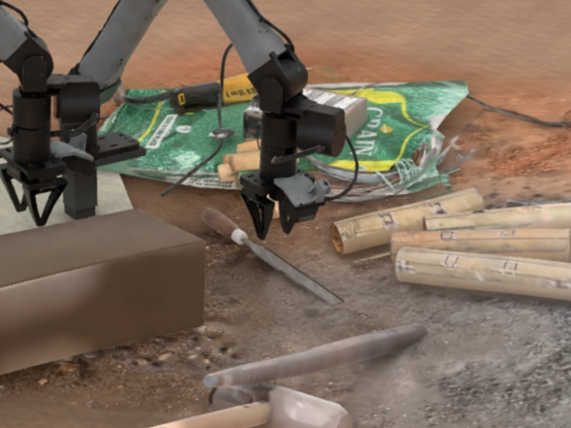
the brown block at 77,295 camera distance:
2.02 meters
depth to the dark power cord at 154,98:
2.94 meters
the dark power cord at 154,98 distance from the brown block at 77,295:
0.98 meters
